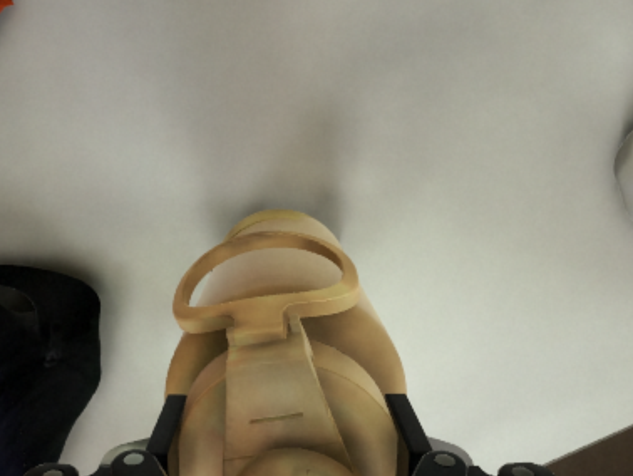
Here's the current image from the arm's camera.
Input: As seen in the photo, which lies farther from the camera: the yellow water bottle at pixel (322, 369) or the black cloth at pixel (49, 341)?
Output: The black cloth
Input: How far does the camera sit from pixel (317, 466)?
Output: 15.0cm
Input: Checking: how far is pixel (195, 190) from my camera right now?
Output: 40.3cm
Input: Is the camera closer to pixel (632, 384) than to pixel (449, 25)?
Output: No
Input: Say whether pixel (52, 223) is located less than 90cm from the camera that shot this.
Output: Yes
